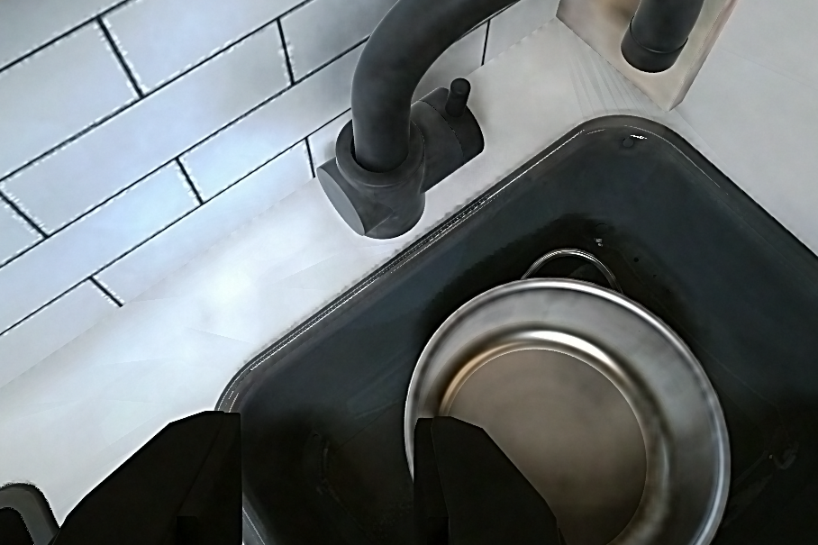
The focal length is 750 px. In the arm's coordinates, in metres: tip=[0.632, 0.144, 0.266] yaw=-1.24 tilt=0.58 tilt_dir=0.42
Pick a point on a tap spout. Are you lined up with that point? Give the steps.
Tap spout: at (431, 16)
Where the gripper would land: (379, 530)
Offset right in the image ≈ 0.024 m
Offset up in the image ≈ 0.124 m
Image right, in the arm's axes = (cos(yaw), sin(yaw)) = (cos(-1.24), sin(-1.24)) = (0.325, -0.946)
Image up, in the arm's axes = (-sin(yaw), cos(yaw)) = (0.946, 0.325)
Move = offset right · image right + offset up · image up = 0.024 · (0.325, -0.946) + 0.124 · (0.946, 0.325) = (0.125, 0.018) m
Target = tip + move = (0.632, 0.144) + (0.125, 0.018) = (0.757, 0.162) m
Distance to move = √(0.125² + 0.018²) = 0.126 m
Lined up (within 0.02 m)? 0.126 ≥ 0.02, so no
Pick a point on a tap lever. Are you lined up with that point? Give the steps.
Tap lever: at (445, 99)
Where the gripper would land: (379, 530)
Offset right in the image ≈ 0.032 m
Offset up in the image ≈ 0.152 m
Image right, in the arm's axes = (cos(yaw), sin(yaw)) = (cos(-1.24), sin(-1.24)) = (0.325, -0.946)
Image up, in the arm's axes = (-sin(yaw), cos(yaw)) = (0.946, 0.325)
Move = offset right · image right + offset up · image up = 0.032 · (0.325, -0.946) + 0.152 · (0.946, 0.325) = (0.154, 0.019) m
Target = tip + move = (0.632, 0.144) + (0.154, 0.019) = (0.786, 0.163) m
Distance to move = √(0.154² + 0.019²) = 0.155 m
Lined up (within 0.02 m)? 0.155 ≥ 0.02, so no
